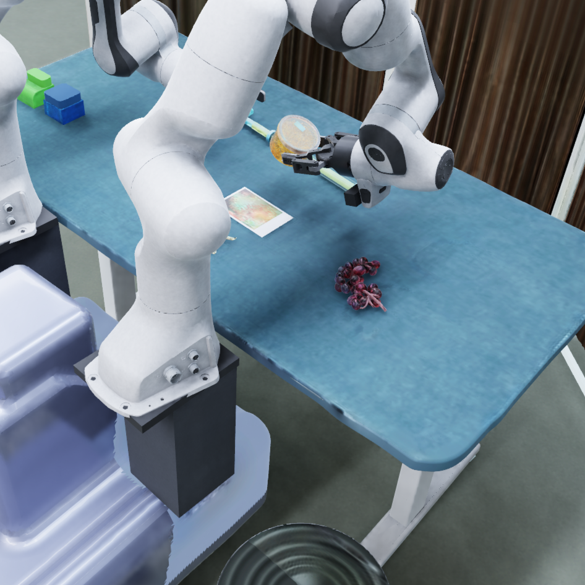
distance the photo card at pixel (260, 214) and the blue block at pixel (60, 101)
I need it in m.
Answer: ~0.54 metres
depth of the blue block at pixel (60, 101)
I need it in m.
Answer: 1.86 metres, roughly.
At what distance from the camera does the point at (420, 509) appear? I need it in m.
Answer: The depth is 2.04 metres.
Looking at this photo, what's the depth of the photo card at pixel (260, 214)? I need it in m.
Answer: The depth is 1.70 metres.
Which one is more distant from the lens: the point at (67, 442) or the point at (386, 520)?
Answer: The point at (386, 520) is farther.
At what distance from the camera does the point at (385, 55) appear? I need it in m.
Answer: Roughly 1.21 metres from the viewpoint.
The point at (20, 204) is how far from the camera? I need it in m.
Answer: I'd say 1.57 metres.
What's the range from the camera to the point at (135, 408)? I need it in m.
Answer: 1.30 metres, roughly.
